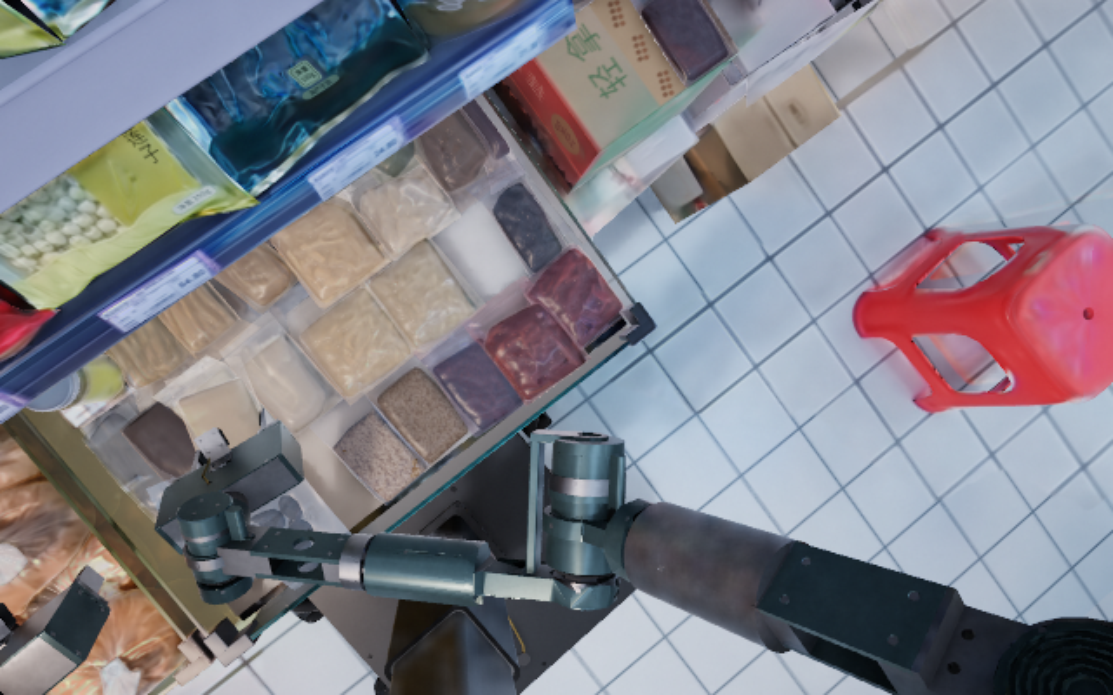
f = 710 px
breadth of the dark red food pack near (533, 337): 10.5 centimetres
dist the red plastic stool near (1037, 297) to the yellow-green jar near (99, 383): 168.6 centimetres
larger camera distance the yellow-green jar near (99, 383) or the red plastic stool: the red plastic stool
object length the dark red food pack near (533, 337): 14.8 centimetres
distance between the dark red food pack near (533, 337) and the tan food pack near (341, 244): 28.0 centimetres
